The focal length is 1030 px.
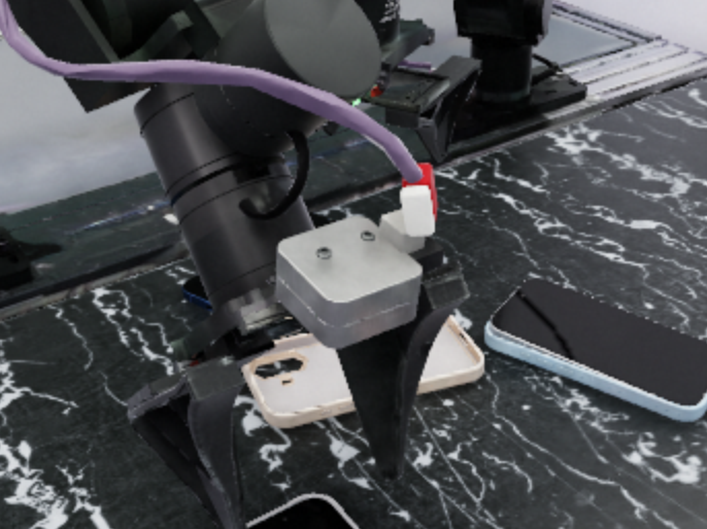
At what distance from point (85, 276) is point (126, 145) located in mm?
223

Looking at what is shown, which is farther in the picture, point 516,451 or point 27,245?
point 27,245

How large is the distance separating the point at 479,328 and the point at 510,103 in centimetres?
36.8

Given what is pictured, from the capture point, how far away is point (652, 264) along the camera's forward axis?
2.619 ft

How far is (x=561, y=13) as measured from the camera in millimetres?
1319

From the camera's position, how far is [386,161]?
0.96 meters

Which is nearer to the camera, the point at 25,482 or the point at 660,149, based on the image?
the point at 25,482

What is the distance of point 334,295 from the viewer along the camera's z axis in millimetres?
356

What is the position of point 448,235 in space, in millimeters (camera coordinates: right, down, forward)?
(77, -23, 837)

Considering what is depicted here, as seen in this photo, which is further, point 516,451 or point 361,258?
point 516,451

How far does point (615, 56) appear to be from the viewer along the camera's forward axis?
3.931 feet

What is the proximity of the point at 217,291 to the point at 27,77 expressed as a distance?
0.78 m

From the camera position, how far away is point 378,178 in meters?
0.94

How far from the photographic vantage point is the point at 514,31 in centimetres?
97.0

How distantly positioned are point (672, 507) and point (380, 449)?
184 millimetres

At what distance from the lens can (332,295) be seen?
1.168 ft

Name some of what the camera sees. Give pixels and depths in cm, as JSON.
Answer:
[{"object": "blue phone case", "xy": [539, 361], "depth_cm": 68.1}, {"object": "black phone", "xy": [559, 326], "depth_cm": 69.7}]

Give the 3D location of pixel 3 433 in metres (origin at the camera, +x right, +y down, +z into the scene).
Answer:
(-0.217, 0.105, 0.630)
